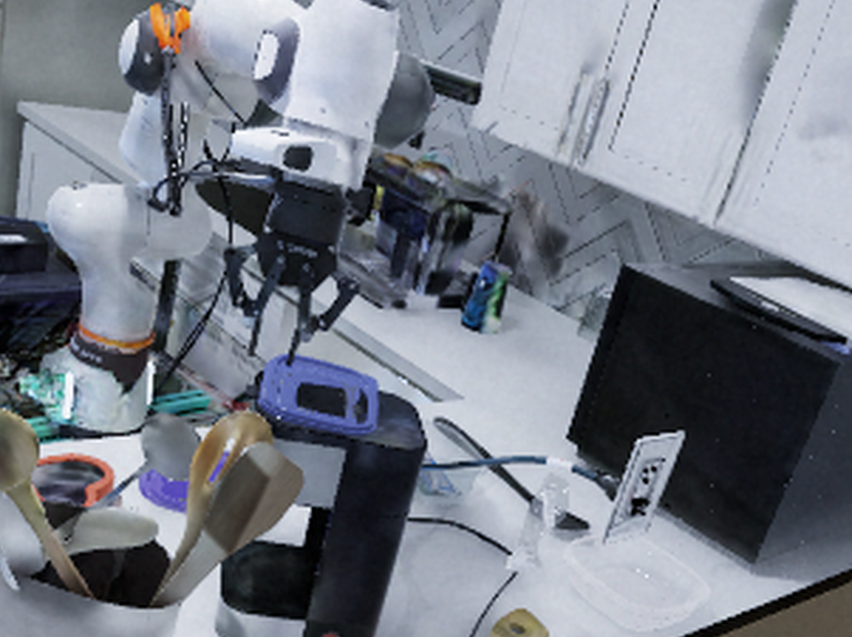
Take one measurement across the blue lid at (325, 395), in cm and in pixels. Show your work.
True size ~ 11.9 cm
Edges: (260, 382), (379, 406)
Apparent size = sqrt((379 - 260)**2 + (406 - 382)**2) = 121 px
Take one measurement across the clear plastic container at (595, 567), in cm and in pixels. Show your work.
True size ~ 17.6 cm
Edges: (572, 540), (687, 617)
Apparent size = sqrt((687 - 572)**2 + (617 - 540)**2) = 138 px
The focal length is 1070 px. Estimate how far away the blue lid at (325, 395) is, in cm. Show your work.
Depth = focal length * true size / apparent size = 1070 * 11.9 / 121 = 105.2 cm
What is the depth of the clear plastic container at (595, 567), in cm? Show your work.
Depth = focal length * true size / apparent size = 1070 * 17.6 / 138 = 136.5 cm
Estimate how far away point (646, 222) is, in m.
2.307
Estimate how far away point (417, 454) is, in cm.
101.3
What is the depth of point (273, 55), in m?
1.014
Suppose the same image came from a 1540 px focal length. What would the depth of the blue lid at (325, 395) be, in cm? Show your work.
Depth = focal length * true size / apparent size = 1540 * 11.9 / 121 = 151.5 cm
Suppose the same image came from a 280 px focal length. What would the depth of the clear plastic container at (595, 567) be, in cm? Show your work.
Depth = focal length * true size / apparent size = 280 * 17.6 / 138 = 35.7 cm
